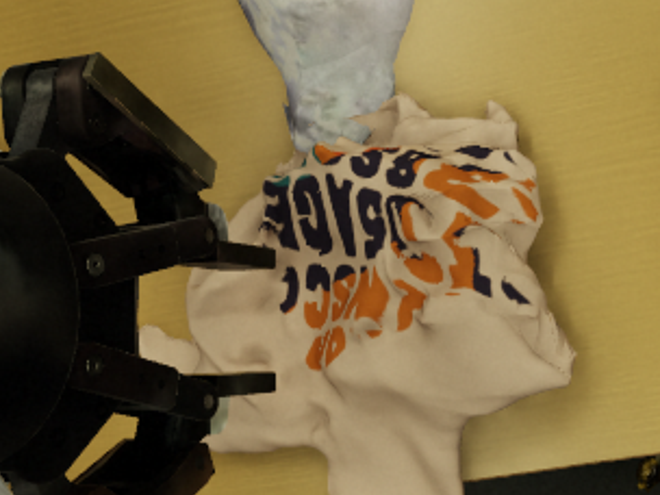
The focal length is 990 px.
**Question:** Of the surface at (537,322) and the surface at (42,124), is the latter farther from the camera?
**Answer:** no

**Question:** Let me know the depth of the surface at (331,489). (in inches)
**Answer:** 22.0

**Question:** Compute the depth of the surface at (218,443) in camera coordinates. (in inches)
**Answer:** 22.0

